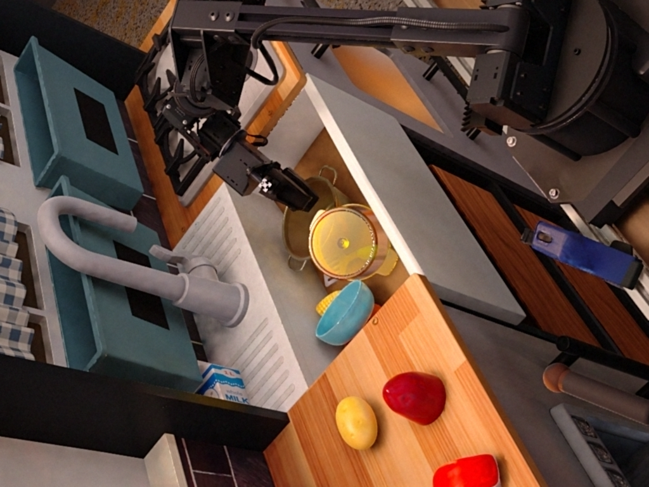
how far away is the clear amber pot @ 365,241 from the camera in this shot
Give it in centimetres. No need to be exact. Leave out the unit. 94
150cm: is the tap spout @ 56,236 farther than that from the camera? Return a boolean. false
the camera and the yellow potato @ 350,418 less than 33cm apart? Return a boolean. false
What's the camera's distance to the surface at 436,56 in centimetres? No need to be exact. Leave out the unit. 141
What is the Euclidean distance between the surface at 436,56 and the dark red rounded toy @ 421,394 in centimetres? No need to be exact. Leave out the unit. 79
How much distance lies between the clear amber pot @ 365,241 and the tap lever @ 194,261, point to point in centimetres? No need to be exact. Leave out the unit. 19
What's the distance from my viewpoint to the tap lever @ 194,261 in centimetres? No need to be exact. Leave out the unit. 101
